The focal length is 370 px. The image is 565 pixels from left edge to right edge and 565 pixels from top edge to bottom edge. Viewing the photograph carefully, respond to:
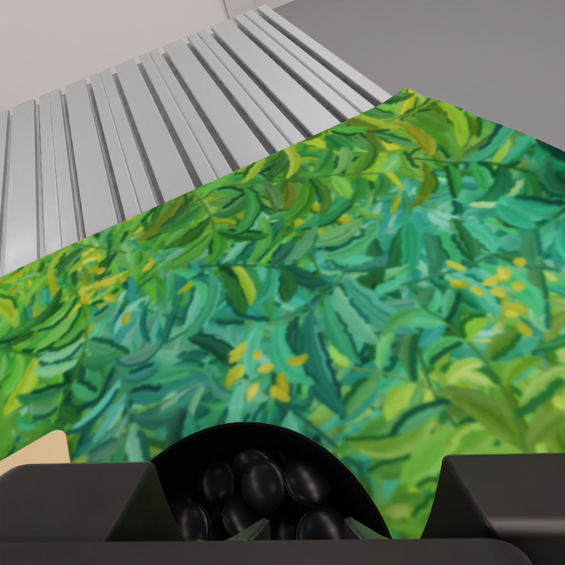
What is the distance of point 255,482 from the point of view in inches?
6.56

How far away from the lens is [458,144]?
31.2 cm

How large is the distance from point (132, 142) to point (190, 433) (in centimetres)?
34.7

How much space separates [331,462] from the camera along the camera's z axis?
6.41 inches

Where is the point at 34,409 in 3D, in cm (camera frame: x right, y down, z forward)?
(-16.9, 8.7, 25.5)

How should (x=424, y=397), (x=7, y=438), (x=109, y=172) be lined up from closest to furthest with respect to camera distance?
(x=424, y=397) < (x=7, y=438) < (x=109, y=172)

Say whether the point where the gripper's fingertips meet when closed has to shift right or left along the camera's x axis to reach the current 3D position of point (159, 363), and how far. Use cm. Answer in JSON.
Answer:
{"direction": "left", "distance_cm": 9.4}

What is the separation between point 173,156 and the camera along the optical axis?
39.7 centimetres

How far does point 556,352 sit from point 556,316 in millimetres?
24

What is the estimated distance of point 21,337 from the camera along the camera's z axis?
29.3 centimetres

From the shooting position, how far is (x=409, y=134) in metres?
0.34

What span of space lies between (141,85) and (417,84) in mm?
1559

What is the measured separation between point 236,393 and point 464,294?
15.9 cm

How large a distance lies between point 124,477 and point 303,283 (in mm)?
230

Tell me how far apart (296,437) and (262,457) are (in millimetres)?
21

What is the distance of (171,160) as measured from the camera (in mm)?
394

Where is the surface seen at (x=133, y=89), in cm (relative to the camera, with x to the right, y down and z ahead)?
(-20.4, -26.4, 50.9)

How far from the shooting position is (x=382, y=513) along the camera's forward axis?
18.4 cm

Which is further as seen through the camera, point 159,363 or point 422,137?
point 422,137

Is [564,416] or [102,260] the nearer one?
[564,416]

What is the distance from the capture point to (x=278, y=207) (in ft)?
1.05

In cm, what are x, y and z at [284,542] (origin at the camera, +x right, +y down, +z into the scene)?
(0.0, 2.4, 3.4)

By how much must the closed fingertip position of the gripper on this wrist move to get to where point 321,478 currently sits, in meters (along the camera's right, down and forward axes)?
(0.008, -0.005, 0.026)

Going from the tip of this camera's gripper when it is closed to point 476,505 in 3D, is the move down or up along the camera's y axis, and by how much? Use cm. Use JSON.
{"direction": "up", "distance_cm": 6.8}

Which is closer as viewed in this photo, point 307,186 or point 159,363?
point 159,363

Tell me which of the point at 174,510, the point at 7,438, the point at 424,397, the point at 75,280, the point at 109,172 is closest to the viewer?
the point at 174,510

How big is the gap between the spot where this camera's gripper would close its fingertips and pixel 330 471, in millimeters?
41
